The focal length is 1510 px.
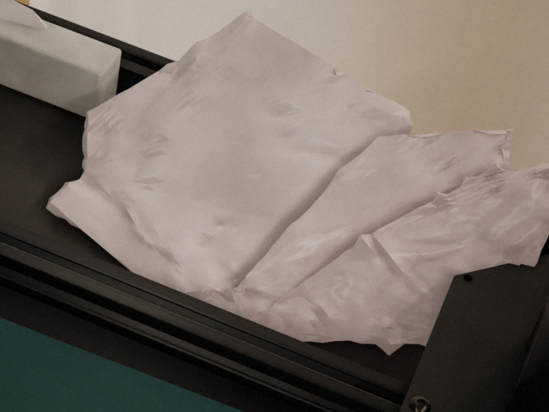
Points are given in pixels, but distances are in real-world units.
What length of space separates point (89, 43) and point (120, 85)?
0.100 ft

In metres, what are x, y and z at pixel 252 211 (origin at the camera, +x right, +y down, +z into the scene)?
(-0.010, 0.002, 0.691)

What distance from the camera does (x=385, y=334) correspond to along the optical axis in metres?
0.661

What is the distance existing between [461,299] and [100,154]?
0.593ft

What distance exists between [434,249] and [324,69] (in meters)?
0.103

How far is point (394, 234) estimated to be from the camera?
2.179 feet

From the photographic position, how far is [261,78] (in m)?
0.704

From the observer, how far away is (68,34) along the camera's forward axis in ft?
2.455

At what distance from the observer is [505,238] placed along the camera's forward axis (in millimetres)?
668

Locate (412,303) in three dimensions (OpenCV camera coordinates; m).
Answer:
(0.061, 0.043, 0.663)

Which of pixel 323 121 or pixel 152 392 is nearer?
pixel 152 392

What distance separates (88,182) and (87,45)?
83 mm

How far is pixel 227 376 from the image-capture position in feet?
2.120

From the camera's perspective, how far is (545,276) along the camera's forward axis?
0.667m

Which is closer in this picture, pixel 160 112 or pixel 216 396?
pixel 216 396

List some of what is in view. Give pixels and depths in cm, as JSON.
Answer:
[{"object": "white crumpled sheet", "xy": [360, 287], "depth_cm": 66.3}]

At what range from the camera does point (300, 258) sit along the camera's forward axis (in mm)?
670
